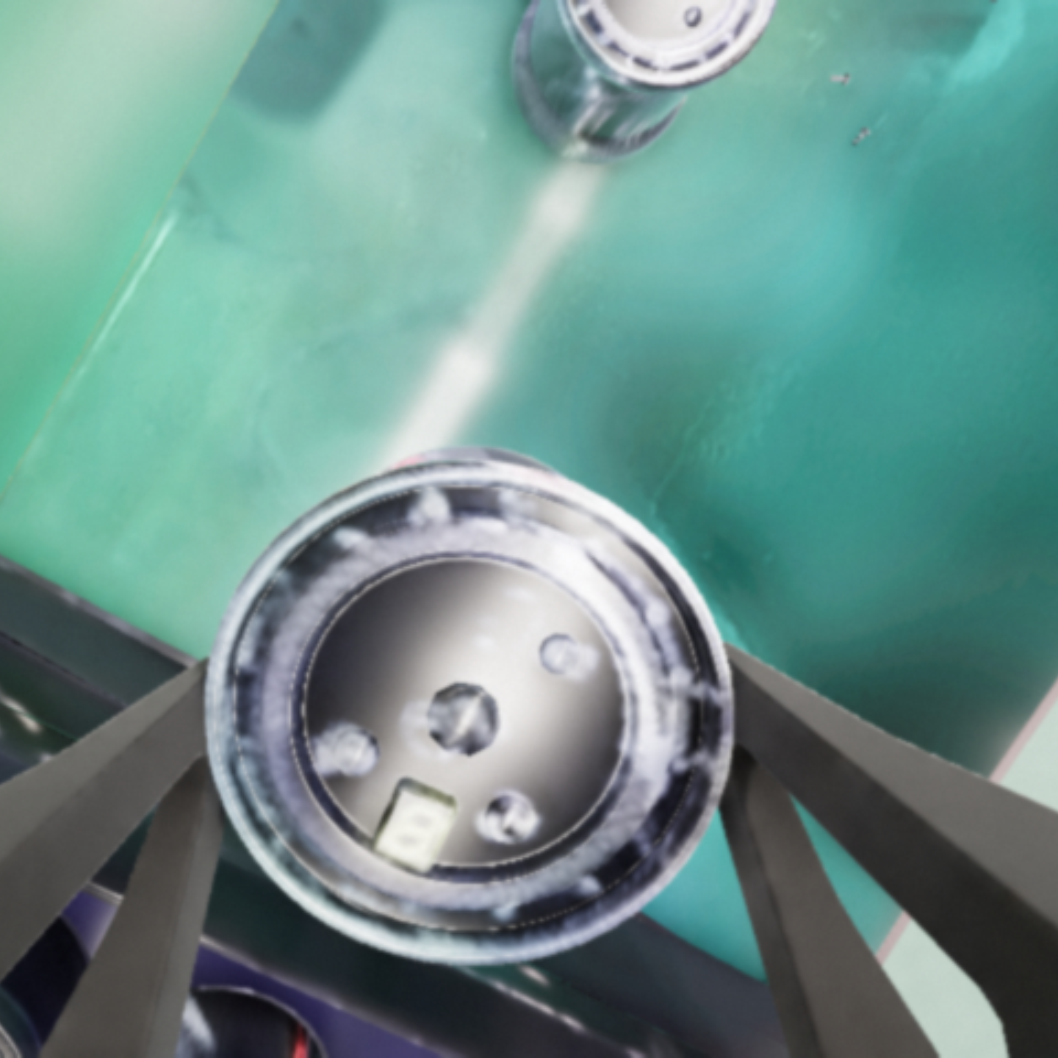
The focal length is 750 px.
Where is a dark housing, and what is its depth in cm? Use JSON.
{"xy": [479, 706], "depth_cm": 10.2}
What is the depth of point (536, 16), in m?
0.27
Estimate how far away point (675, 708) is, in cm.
10.2
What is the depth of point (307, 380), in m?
0.30
